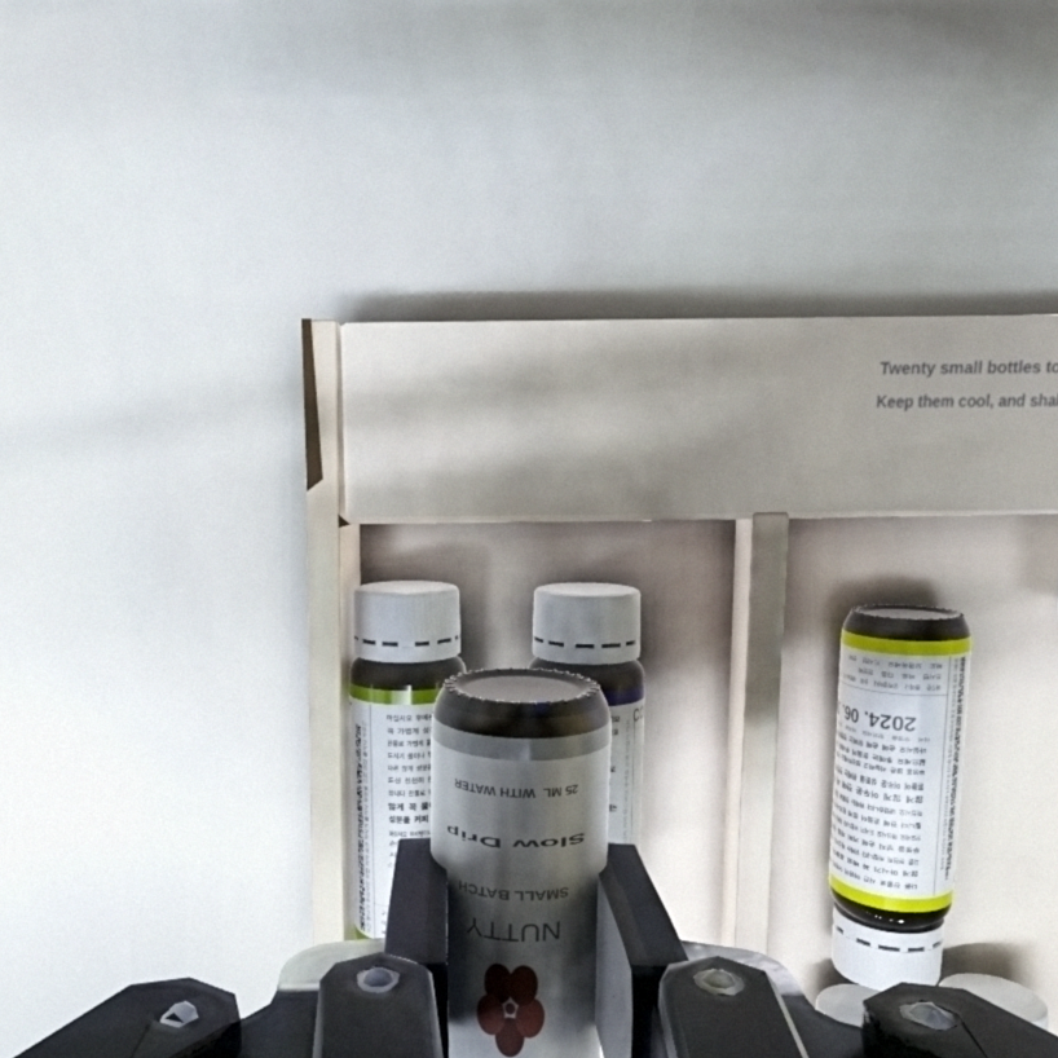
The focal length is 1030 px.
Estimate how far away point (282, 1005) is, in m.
0.11
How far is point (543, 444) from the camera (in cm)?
19.1
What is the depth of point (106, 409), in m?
0.22
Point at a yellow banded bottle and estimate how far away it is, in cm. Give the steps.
Location: (899, 708)
Edge pixels: (890, 928), (908, 605)
Apparent span = √((908 - 890)² + (928 - 605)²) = 324 px
Real span ≈ 6.5 cm
Distance = focal length · real span / apparent span = 1030 · 6.5 / 324 = 20.7 cm
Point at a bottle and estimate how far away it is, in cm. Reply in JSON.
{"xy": [555, 735], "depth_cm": 12.7}
